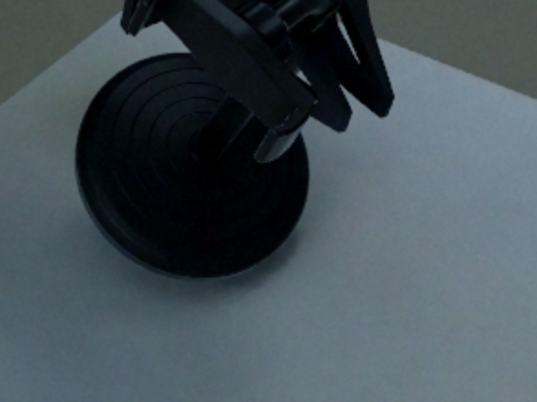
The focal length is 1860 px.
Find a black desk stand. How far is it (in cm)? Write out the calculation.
Location: (172, 207)
Edge pixels: (89, 102), (303, 139)
Apparent span = √((303 - 89)² + (139 - 102)²) = 217 px
Real span ≈ 10.4 cm
Depth = focal length × real span / apparent span = 1860 × 10.4 / 217 = 89.1 cm
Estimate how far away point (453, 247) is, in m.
0.90
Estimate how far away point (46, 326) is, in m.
0.84
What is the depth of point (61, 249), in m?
0.89
